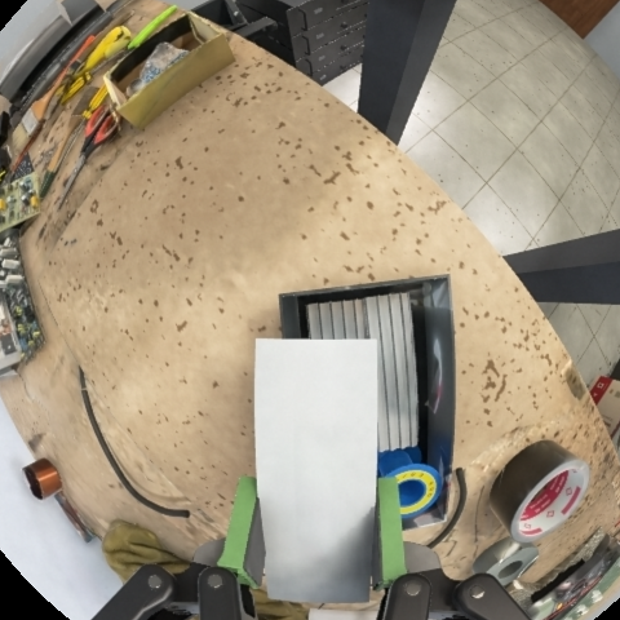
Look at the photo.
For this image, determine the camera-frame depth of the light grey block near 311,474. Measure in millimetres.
I'd estimate 86 millimetres.
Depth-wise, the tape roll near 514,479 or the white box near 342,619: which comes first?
The closer one is the tape roll.
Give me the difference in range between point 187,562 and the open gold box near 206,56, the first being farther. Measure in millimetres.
It's 53 millimetres farther away.
